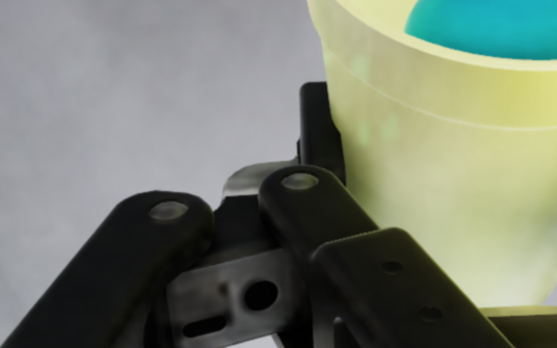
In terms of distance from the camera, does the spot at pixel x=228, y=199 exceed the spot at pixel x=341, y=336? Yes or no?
yes
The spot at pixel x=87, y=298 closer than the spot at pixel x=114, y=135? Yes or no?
yes
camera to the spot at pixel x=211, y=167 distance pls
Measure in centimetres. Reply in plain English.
The camera is separated from the spot at pixel x=211, y=167 by 28.6 centimeters.
